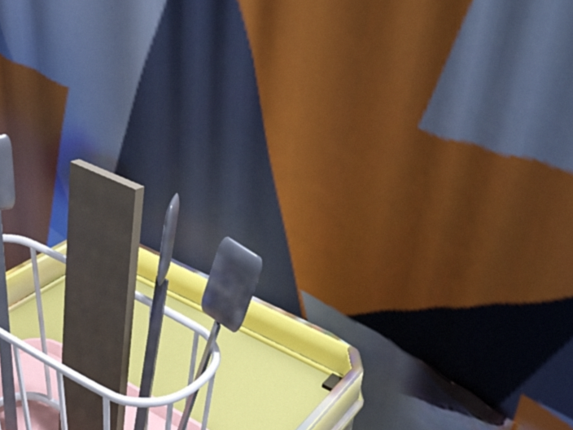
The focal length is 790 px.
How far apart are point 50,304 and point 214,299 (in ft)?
1.071

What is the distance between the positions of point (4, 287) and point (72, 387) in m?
0.081

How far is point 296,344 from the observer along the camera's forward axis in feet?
2.145

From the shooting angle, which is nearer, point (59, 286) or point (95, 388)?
point (95, 388)

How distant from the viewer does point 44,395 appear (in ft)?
1.891

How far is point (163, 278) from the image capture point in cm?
44.5

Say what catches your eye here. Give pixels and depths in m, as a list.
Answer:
- wooden board [102, 313]: 0.484 m
- metal utensil [242, 264]: 0.407 m

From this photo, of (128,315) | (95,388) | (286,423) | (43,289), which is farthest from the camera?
(43,289)

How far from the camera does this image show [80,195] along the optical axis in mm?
467

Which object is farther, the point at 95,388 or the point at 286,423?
the point at 286,423

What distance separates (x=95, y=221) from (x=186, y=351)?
0.734 ft

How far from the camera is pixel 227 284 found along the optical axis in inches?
16.37

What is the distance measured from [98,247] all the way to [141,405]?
11.3cm

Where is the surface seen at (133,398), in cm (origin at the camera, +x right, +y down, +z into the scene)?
(-7.8, 9.3, 39.8)

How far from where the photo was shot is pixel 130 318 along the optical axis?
478mm

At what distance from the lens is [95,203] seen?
461 mm

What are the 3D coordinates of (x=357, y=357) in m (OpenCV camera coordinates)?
(0.056, 0.111, 0.611)

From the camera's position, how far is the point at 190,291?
0.705 metres
